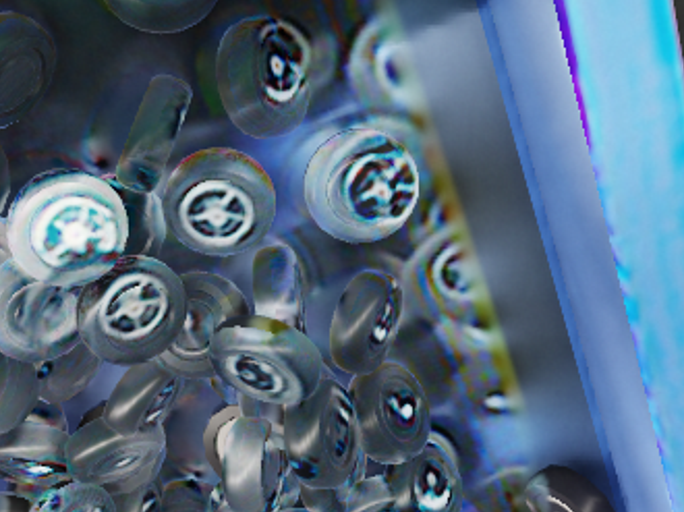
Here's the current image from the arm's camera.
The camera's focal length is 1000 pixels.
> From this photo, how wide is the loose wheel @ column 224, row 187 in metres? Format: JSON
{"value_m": 0.034}
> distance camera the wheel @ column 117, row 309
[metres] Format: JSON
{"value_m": 0.298}
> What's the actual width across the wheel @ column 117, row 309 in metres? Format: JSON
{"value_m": 0.034}
